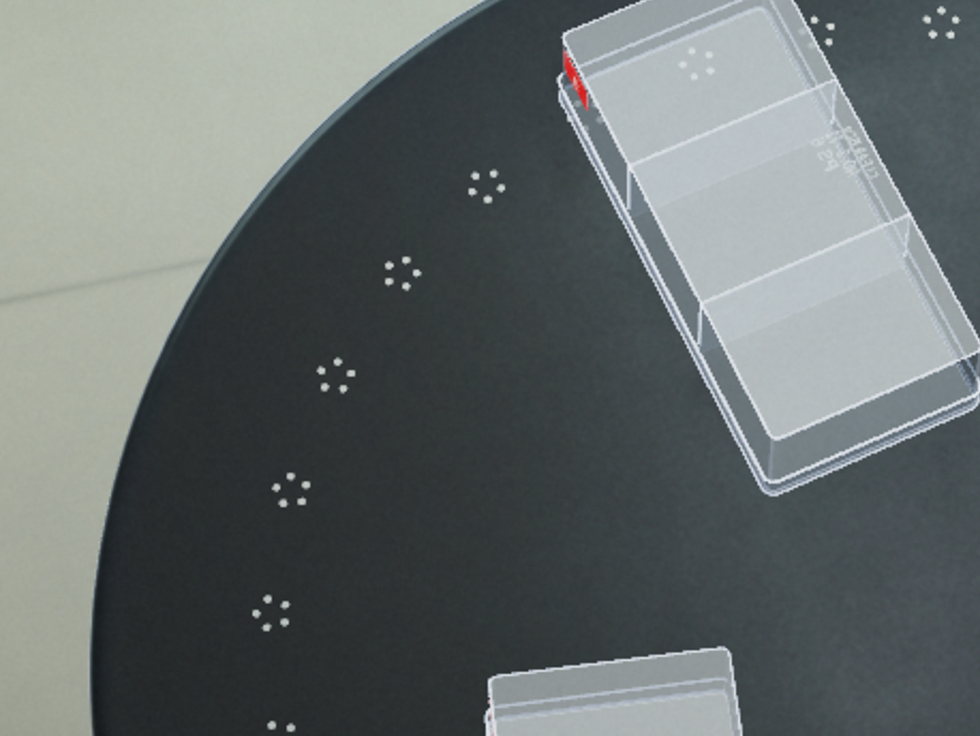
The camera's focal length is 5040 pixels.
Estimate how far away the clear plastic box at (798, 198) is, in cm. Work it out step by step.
Real size: about 10.3 cm
Edges: (659, 271), (879, 156)
Size in the image = sqrt((879 - 659)^2 + (271 - 156)^2) = 248 px
Depth = focal length * real size / size in the image = 5040 * 10.3 / 248 = 209.3 cm
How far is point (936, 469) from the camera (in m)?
2.088
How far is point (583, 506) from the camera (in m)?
2.077
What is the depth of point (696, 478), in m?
2.084
